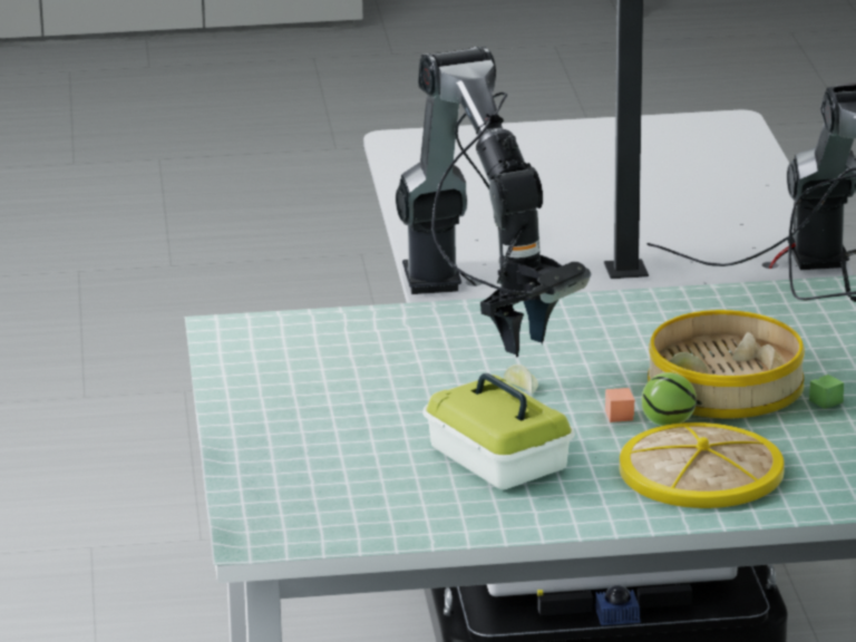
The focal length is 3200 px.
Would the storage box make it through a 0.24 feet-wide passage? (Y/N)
N
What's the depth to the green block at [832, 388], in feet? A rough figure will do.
15 feet
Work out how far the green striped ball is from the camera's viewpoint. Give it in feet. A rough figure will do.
14 feet
